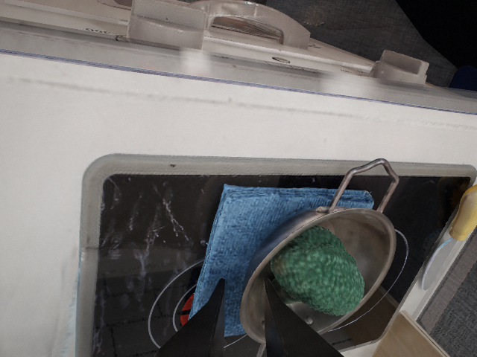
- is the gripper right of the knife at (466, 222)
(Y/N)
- N
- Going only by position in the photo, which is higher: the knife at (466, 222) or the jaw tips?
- the knife at (466, 222)
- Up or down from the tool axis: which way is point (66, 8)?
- up
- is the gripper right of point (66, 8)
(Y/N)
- Y
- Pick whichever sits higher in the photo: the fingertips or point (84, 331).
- the fingertips
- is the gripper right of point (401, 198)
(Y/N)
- N
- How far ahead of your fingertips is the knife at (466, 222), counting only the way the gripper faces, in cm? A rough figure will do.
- 9 cm
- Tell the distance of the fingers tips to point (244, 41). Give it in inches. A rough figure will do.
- 7 in
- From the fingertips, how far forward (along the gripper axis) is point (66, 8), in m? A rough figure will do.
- 0.05 m
